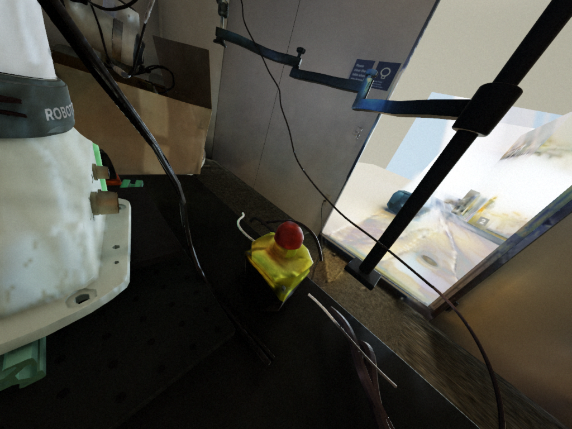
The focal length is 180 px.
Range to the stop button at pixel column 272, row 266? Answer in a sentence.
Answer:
The camera is separated from the stop button at pixel column 272, row 266 by 8.1 inches.
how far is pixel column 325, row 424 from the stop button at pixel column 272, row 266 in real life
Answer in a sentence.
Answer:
The segment joining the stop button at pixel column 272, row 266 and pixel column 325, row 424 has a length of 5.7 inches.
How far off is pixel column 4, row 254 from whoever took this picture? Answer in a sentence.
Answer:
Pixel column 4, row 254 is at a depth of 4.2 inches.
